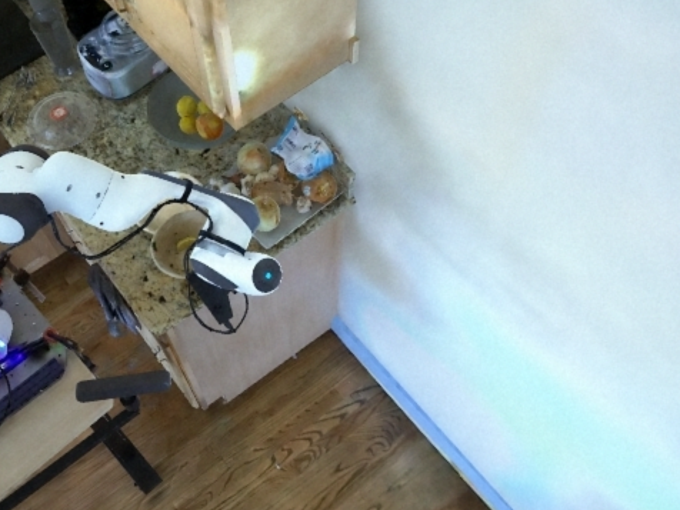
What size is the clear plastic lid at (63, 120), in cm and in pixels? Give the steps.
Physical size ≈ 21.5 cm
Edges: (27, 120), (96, 120)
Size in pixels = 96 - 27 = 69 px
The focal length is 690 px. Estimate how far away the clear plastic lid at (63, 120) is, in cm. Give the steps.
Depth = focal length × physical size / size in pixels = 690 × 21.5 / 69 = 215.0 cm
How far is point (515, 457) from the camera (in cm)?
202.4
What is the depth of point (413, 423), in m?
2.531
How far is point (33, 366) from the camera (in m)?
1.731
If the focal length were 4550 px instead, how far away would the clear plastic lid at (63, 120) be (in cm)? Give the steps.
Depth = focal length × physical size / size in pixels = 4550 × 21.5 / 69 = 1417.8 cm
